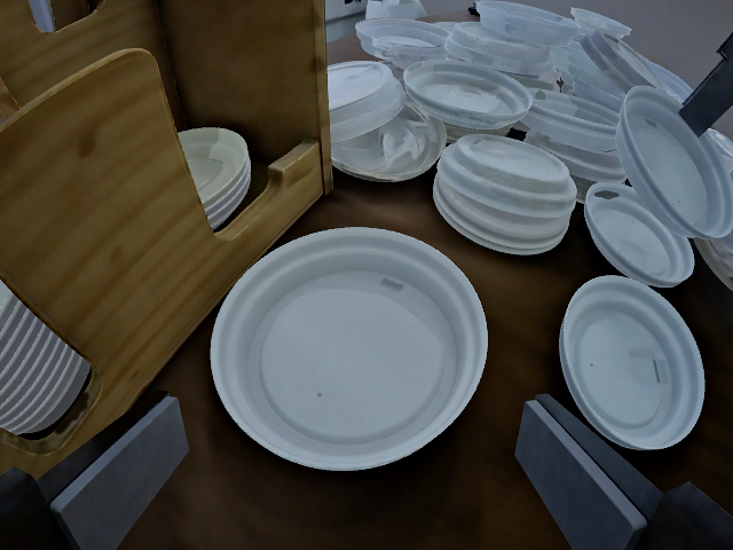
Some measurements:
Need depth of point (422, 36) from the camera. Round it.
roughly 29 cm

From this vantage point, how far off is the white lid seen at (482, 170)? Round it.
roughly 16 cm

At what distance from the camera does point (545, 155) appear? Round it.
roughly 18 cm

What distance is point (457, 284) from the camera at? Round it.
roughly 12 cm

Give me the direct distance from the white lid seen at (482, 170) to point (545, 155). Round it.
roughly 6 cm

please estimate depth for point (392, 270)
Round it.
roughly 14 cm

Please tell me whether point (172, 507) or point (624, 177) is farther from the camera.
point (624, 177)

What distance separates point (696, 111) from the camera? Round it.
roughly 12 cm

